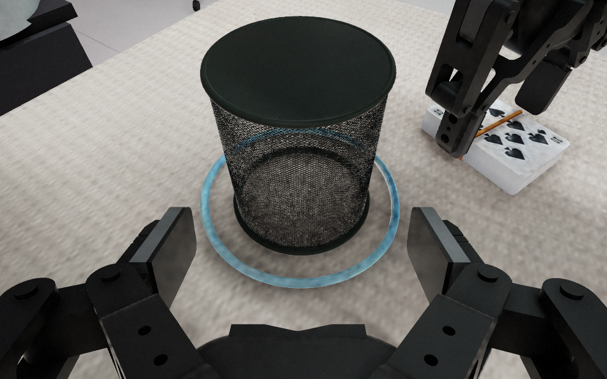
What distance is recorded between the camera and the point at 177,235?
0.399ft

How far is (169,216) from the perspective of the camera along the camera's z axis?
126 millimetres

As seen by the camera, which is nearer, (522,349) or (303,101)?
(522,349)

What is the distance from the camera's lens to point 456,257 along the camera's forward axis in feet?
0.338

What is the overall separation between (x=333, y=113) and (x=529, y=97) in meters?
0.205

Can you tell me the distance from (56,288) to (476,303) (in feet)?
0.349

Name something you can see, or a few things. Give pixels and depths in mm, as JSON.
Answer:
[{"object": "black mesh pen cup", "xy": [306, 64], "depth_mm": 151}, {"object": "light blue ring", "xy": [385, 173], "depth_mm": 237}]

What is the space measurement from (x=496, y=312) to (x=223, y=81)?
12.3cm

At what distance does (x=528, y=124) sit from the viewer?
24.8 centimetres

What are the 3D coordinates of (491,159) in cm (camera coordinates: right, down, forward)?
(12.4, -2.0, 23.0)

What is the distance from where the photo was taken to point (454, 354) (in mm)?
66

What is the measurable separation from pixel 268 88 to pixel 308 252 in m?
0.099

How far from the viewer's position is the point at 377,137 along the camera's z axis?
0.538 ft

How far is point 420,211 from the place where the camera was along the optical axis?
12.8cm

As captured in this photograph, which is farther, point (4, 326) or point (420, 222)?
point (420, 222)

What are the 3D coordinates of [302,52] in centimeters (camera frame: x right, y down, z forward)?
(0.0, -6.2, 15.7)

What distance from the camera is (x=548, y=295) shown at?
0.087 meters

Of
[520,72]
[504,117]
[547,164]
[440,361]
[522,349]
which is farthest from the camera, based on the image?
[504,117]
